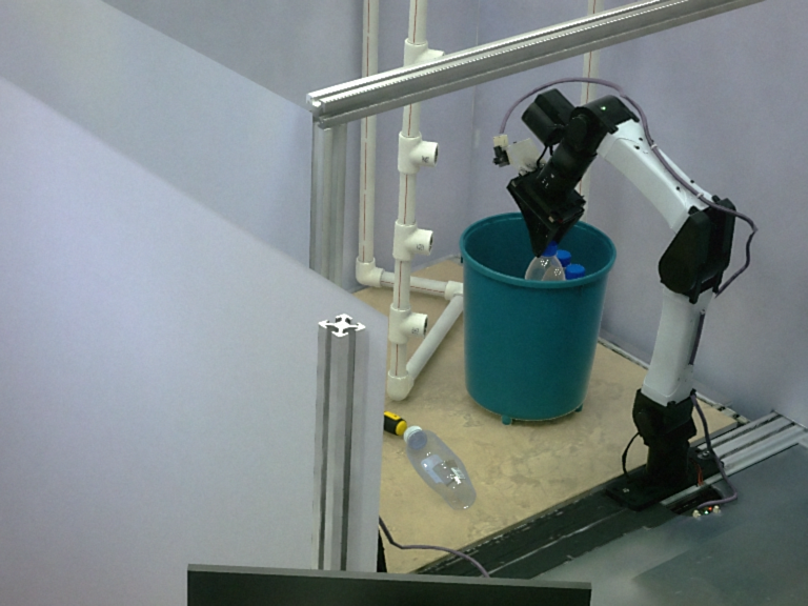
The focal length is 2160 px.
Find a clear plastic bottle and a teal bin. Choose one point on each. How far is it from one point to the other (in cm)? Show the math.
Clear plastic bottle: pixel (451, 483), depth: about 319.9 cm
Teal bin: pixel (529, 331), depth: about 332.6 cm
Offset across the image: about 25.4 cm
Depth offset = 332.6 - 319.9 = 12.7 cm
Distance = sqrt(offset across the image^2 + depth offset^2) = sqrt(25.4^2 + 12.7^2) = 28.4 cm
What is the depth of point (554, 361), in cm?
336.0
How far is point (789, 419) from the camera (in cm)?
348.1
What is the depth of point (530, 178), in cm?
325.3
